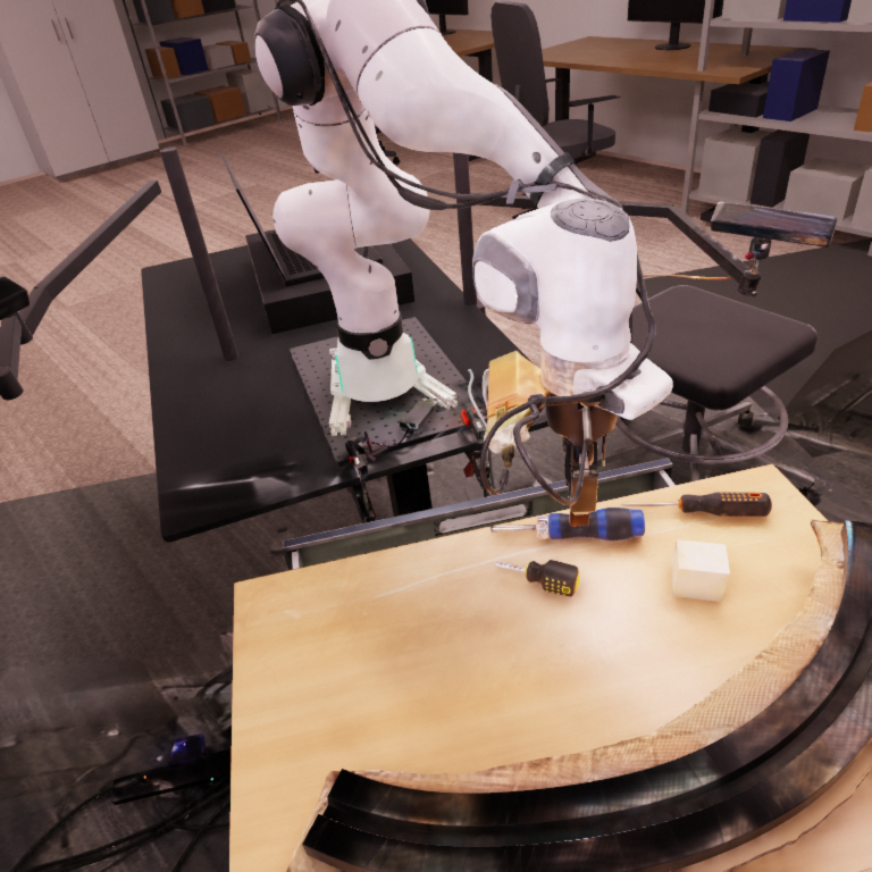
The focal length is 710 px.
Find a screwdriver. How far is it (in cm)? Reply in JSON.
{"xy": [545, 575], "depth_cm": 78.4}
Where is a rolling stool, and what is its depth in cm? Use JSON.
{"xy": [703, 324], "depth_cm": 194.7}
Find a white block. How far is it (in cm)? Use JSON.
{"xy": [693, 562], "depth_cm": 75.7}
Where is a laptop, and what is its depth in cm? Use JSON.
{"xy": [298, 273], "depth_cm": 170.1}
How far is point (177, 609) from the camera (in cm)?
199.0
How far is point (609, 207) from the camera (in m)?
0.631
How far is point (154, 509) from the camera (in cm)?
234.6
